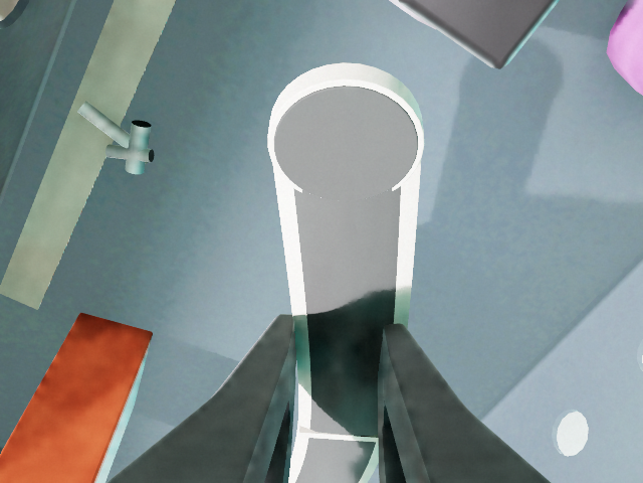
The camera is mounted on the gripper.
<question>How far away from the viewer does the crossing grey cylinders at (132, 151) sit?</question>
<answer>0.149 m.</answer>
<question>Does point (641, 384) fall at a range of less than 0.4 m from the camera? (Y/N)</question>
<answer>Y.</answer>
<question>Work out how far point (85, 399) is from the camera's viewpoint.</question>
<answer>0.156 m.</answer>
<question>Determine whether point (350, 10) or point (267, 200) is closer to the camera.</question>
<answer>Point (350, 10).</answer>
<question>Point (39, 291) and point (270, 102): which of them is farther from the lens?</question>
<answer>Point (39, 291).</answer>
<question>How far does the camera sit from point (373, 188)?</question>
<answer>0.087 m.</answer>
